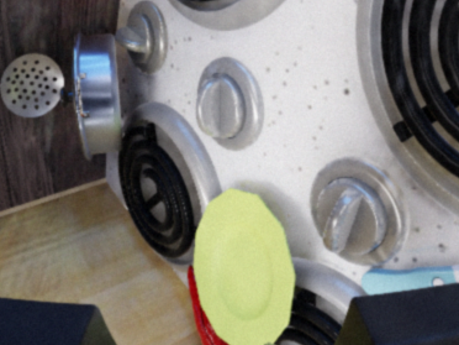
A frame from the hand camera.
**Okay, and how long is the silver metal pot located at (94, 103)? Reply in plain English.**
Looks like 8.4 cm.

**Taking depth into account, what's the distance between the green plate located at (241, 255) and the silver slotted ladle located at (4, 84)? Reply in plain English.**
Just about 20.5 cm.

**Where along the depth axis is the silver metal pot located at (94, 103), counting from the camera? Reply in plain English.**
It's roughly 24.8 cm from the lens.

